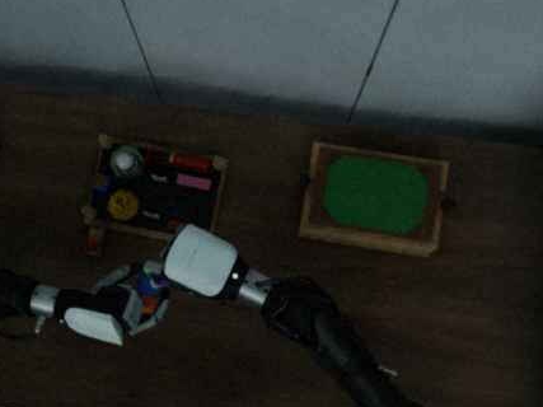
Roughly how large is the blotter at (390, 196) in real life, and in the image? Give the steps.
Actual size ≈ 21.0 cm
Edge pixels: (314, 185), (437, 204)
Apparent size = √((437 − 314)² + (204 − 185)²) = 124 px
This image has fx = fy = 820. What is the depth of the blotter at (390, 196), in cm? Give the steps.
Depth = focal length × actual size ÷ apparent size = 820 × 21.0 ÷ 124 = 138.9 cm
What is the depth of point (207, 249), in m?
1.153
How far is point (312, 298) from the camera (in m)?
1.128
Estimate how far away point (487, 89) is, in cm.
136.3
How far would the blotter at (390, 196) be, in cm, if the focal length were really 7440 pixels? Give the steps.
Depth = focal length × actual size ÷ apparent size = 7440 × 21.0 ÷ 124 = 1260.0 cm
